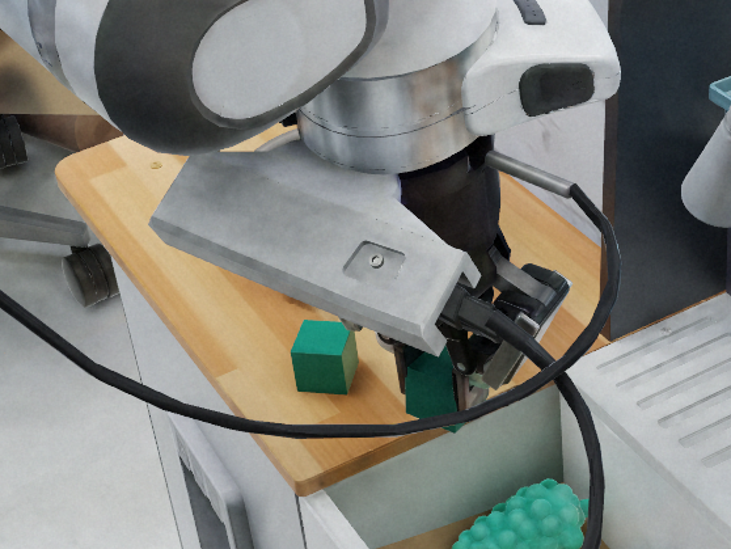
Q: Estimate the camera's range to the green cube block seen at [330, 358]. Report lengths in centimetres. A rough figure will do. Tell me briefly.
A: Its depth is about 86 centimeters.
Q: I'd like the distance from the camera to pixel [446, 228]. Report lengths in centimetres. A rough figure will do. Tell me briefly.
A: About 65 centimeters.
Q: How much farther from the viewer is pixel [594, 77] than pixel [163, 142] (centimetres)? A rough figure will do. Tell me briefly.
A: Depth difference is 9 centimeters.
Q: Is pixel [274, 39] more in the foreground than pixel [681, 395]? (Y/N)
A: Y
Q: The green cube block seen at [330, 358] is how far from pixel [681, 395] (centimetres)? A rough figure will do. Tell me briefly.
A: ~19 centimeters
Q: Measure the straight-line distance from pixel [274, 39] to pixel [601, 490]. Report lengths in centimetres. A rough figure will do. Tell me briefly.
A: Straight line: 19 centimeters.
